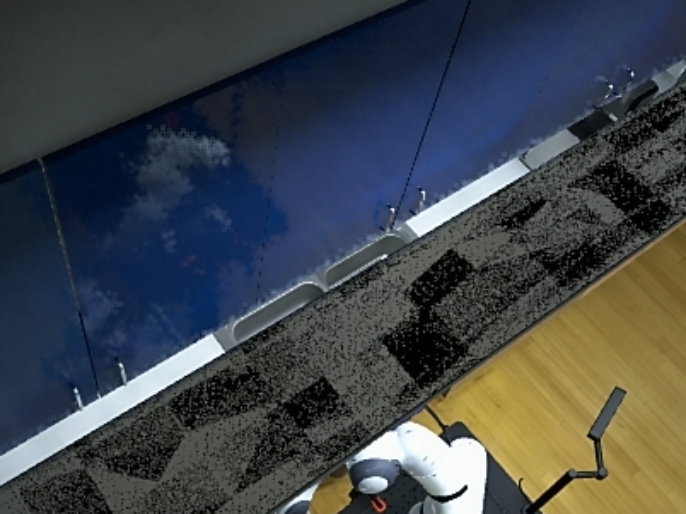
The scene depth at the spot at (558, 424) is 11.8ft.
The scene depth at the blue cabinet door located at (321, 192) is 6.0ft.
The scene depth at the cupboard door located at (664, 52) is 8.8ft.
The scene depth at the spot at (400, 168) is 6.6ft.
The scene depth at the spot at (369, 323) is 2.4ft.
The scene depth at the spot at (502, 489) is 8.1ft.
Seen from the camera, the spot at (297, 395) lies at a depth of 2.2ft.
